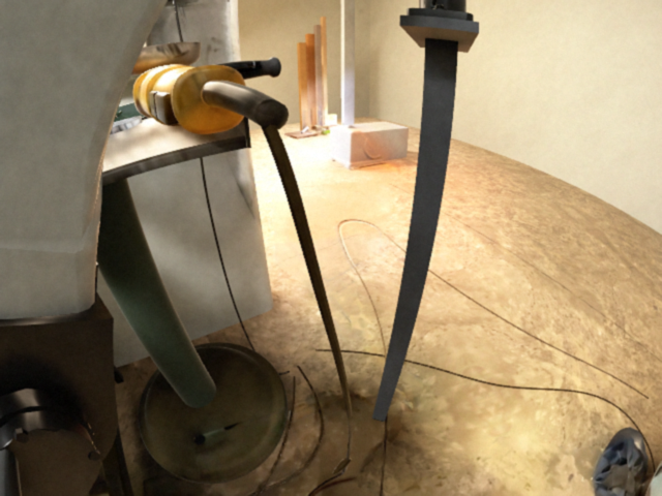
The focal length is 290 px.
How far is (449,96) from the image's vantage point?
0.321 meters

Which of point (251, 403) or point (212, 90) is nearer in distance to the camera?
point (212, 90)

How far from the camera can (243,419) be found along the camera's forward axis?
28.43 inches

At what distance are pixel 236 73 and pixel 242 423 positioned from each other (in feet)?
2.783

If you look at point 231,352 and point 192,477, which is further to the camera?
point 231,352

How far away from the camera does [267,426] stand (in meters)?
0.758

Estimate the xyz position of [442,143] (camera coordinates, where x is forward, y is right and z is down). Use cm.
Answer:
(35.8, 14.9, -14.0)

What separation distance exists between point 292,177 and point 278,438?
89.5cm

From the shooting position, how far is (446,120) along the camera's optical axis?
1.115 feet

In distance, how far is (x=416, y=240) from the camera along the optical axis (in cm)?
45.1

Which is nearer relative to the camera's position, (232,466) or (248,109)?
(248,109)

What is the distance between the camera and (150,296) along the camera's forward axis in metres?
0.514

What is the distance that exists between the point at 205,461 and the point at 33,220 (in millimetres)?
895

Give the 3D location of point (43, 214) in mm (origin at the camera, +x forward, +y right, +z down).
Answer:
(42, -63, -7)

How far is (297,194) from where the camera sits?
4.34 inches

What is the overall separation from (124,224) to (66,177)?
1.613ft

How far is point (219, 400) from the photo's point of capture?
76.0 centimetres
